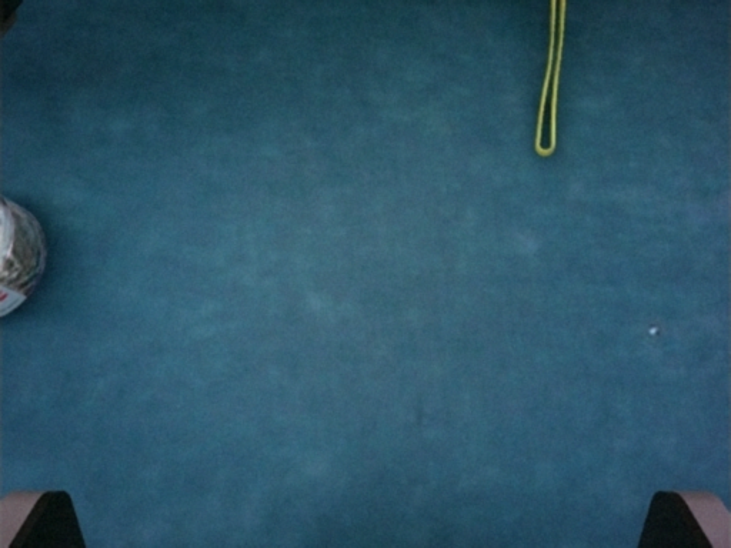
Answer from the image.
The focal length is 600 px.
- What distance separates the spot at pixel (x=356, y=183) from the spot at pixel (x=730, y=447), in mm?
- 201 mm
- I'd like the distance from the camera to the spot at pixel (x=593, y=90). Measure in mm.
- About 301 mm from the camera.
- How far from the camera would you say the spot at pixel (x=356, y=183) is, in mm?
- Depth: 288 mm.
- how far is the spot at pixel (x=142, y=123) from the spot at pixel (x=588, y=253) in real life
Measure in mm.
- The distance is about 225 mm.
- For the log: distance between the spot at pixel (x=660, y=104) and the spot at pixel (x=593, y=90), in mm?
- That's roughly 34 mm.
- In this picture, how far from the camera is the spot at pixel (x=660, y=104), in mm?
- Its depth is about 298 mm.
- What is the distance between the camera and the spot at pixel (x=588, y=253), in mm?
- It's about 278 mm away.
